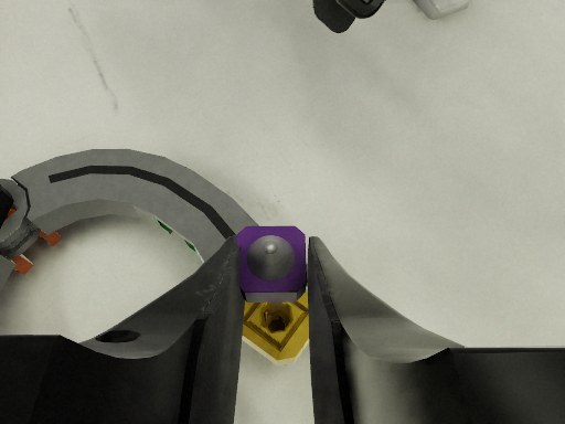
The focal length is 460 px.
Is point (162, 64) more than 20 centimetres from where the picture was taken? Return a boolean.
true
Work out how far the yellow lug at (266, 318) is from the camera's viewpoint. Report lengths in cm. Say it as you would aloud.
nineteen centimetres
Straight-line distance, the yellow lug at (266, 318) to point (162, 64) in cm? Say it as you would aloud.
nineteen centimetres
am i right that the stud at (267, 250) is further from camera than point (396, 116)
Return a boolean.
false
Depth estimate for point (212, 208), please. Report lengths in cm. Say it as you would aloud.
twenty-one centimetres
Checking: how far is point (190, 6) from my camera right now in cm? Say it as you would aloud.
thirty-three centimetres
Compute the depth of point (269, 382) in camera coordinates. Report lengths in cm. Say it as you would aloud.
twenty-one centimetres
